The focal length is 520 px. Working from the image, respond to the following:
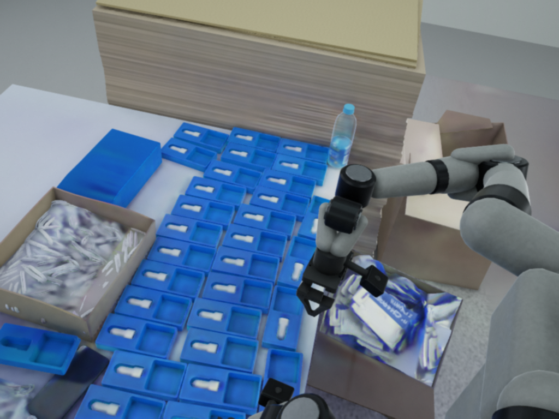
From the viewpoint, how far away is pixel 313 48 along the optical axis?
4.920 ft

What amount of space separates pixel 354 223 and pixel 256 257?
53.1 centimetres

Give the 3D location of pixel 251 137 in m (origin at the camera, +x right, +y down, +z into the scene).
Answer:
(-0.089, -0.235, 1.684)

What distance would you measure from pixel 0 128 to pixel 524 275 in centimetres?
157.8

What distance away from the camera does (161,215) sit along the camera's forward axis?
144.1 cm

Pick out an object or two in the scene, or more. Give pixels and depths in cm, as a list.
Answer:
- blue tray (198, 229): 141.4 cm
- brown cardboard box (50, 311): 111.5 cm
- light blue water bottle (346, 130): 153.6 cm

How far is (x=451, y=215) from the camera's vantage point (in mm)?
1843

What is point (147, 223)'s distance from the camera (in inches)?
51.86

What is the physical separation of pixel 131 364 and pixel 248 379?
0.25m

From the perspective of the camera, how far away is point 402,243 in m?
2.16

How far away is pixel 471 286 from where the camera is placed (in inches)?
90.51

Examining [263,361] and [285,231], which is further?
[285,231]

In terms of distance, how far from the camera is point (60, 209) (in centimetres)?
135.7

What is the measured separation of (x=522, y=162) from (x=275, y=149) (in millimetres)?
877

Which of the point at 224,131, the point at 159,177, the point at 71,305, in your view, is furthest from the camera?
the point at 224,131

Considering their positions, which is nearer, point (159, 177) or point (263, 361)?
point (263, 361)

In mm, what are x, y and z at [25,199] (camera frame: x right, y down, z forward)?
(-702, -26, 1435)

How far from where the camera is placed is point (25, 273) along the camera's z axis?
121.5cm
